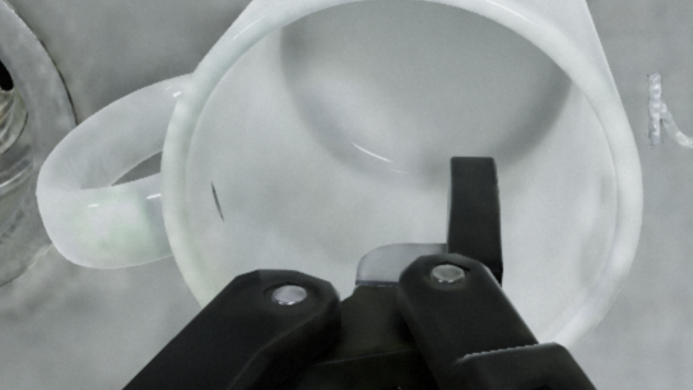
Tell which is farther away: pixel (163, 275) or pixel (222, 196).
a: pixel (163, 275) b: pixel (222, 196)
a
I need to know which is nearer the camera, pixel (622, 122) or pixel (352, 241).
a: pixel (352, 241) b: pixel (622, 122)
b
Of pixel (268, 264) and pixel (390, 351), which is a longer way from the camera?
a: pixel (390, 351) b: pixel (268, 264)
b
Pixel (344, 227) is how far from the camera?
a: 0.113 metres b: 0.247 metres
b
